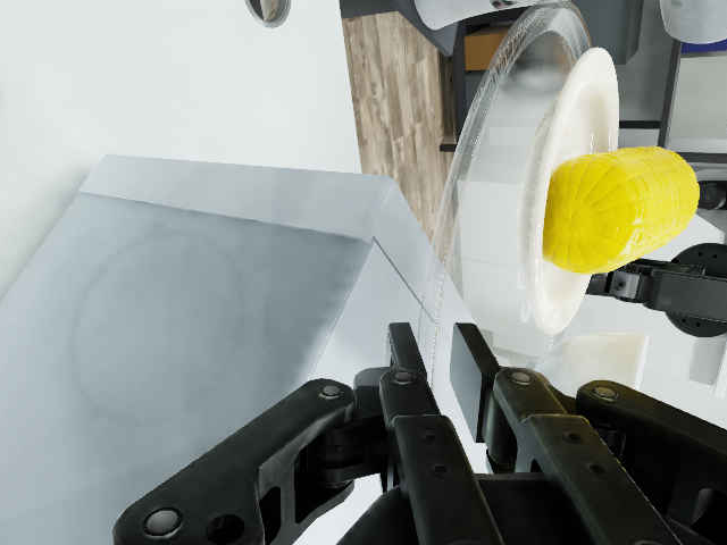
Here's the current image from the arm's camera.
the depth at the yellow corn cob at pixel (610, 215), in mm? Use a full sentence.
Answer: From the lens, the yellow corn cob at pixel (610, 215) is about 180mm away.
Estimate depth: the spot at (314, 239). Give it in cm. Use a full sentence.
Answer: The camera is separated from the spot at (314, 239) by 22.6cm.
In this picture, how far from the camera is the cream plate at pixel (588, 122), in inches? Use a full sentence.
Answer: The estimated depth of the cream plate at pixel (588, 122) from the camera is 10.9in.
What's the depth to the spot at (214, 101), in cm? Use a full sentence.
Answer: Looking through the camera, the spot at (214, 101) is about 44.4cm away.
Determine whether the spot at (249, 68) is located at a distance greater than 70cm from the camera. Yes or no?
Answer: no
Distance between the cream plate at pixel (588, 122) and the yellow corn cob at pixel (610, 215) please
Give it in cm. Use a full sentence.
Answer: The cream plate at pixel (588, 122) and the yellow corn cob at pixel (610, 215) are 11.9cm apart.
